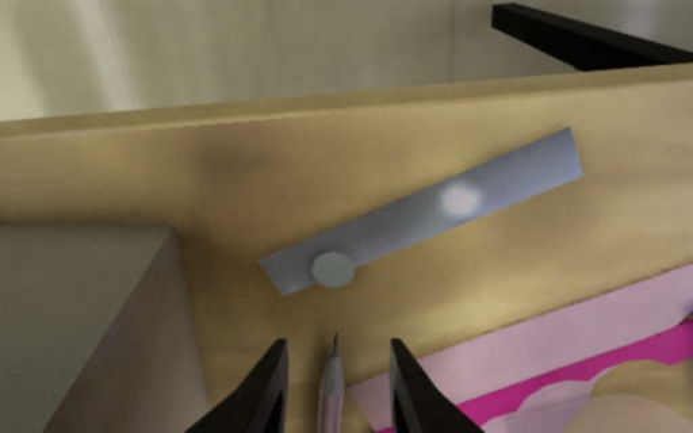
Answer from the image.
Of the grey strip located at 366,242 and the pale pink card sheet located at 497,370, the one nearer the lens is the grey strip.
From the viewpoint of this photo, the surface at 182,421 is 18 centimetres away.
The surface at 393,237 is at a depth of 17 centimetres.
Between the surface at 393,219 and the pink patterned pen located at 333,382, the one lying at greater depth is the pink patterned pen located at 333,382.
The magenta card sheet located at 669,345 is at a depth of 19 centimetres.
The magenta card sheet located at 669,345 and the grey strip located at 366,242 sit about 14 centimetres from each other.
